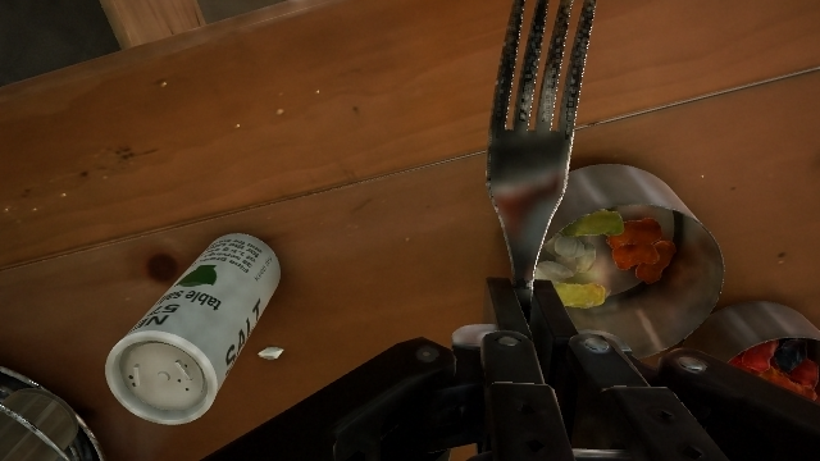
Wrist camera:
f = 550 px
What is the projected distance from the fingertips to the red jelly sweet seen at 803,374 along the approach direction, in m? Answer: 0.103 metres
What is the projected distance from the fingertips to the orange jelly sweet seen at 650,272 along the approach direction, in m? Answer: 0.103 metres
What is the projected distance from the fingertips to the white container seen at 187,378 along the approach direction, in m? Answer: 0.024 metres
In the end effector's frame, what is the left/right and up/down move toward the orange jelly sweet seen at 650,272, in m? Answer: right by 0.083 metres, down by 0.028 metres
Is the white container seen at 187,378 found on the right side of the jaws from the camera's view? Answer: no
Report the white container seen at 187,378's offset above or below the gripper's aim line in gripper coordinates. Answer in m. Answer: down by 0.041 metres
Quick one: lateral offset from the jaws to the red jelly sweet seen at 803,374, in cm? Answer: right by 16.9 centimetres
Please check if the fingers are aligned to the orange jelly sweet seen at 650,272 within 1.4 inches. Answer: no
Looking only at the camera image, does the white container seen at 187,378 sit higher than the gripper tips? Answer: no
